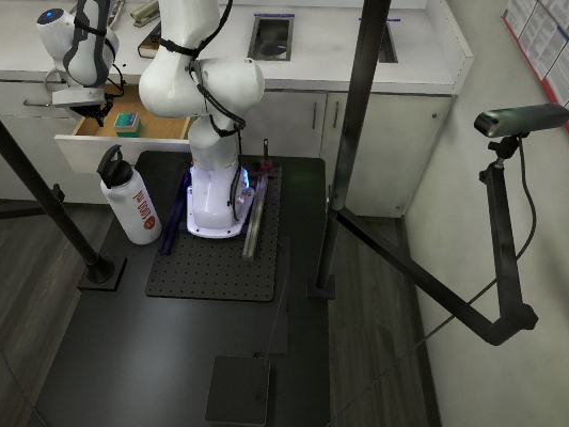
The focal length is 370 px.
How far from the camera would you say the white bottle near column 141, row 232 is? (in cm)
Answer: 93.2
Determine whether the surface at column 167, row 156 or the surface at column 563, row 154 is closer to the camera.
Answer: surface at column 563, row 154
For the surface at column 224, row 139 and the surface at column 405, row 61, which is farther from the camera?
Answer: surface at column 405, row 61
Tell me which of the surface at column 333, row 404 and the surface at column 518, row 53 is more distant from the lens.
Answer: surface at column 333, row 404
Find the distance between the surface at column 137, row 61 and the camera. (in cm)
Answer: 138.7
how far between the surface at column 137, row 61 and the white bottle near column 141, row 232
(in cm)
Answer: 78.9
